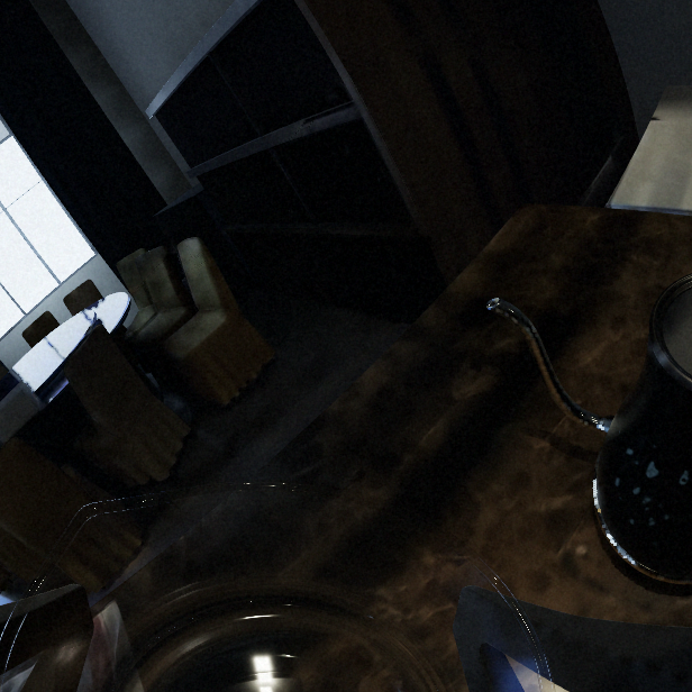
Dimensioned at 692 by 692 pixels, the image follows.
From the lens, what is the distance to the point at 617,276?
0.45 meters

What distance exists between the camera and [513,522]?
0.32 metres

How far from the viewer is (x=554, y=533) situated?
0.29 meters

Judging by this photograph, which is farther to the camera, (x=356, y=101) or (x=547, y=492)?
(x=356, y=101)

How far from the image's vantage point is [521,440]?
0.37 meters

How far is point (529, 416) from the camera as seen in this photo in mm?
385

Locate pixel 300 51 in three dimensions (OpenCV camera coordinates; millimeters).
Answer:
(-135, -1124, 1386)

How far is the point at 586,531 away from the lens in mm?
279

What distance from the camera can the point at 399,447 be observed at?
1.417 feet

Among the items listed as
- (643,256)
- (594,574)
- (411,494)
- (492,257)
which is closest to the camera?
(594,574)

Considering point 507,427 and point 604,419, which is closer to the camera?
point 604,419

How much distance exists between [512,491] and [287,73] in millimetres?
1766

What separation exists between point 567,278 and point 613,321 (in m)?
0.10

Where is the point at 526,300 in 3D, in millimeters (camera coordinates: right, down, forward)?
(224, -53, 504)

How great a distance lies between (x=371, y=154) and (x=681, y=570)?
5.501 feet

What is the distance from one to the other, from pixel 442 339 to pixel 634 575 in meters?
0.35

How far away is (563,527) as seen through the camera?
0.957ft

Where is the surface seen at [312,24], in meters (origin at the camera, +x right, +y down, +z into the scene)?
(-0.070, -1.077, 1.176)

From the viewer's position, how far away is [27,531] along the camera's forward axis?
137.8 cm

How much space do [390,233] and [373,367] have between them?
138.2cm

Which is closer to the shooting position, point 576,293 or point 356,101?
point 576,293

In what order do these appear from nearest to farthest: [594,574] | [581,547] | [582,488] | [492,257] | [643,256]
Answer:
[594,574] < [581,547] < [582,488] < [643,256] < [492,257]

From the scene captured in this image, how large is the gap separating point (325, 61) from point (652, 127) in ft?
3.75
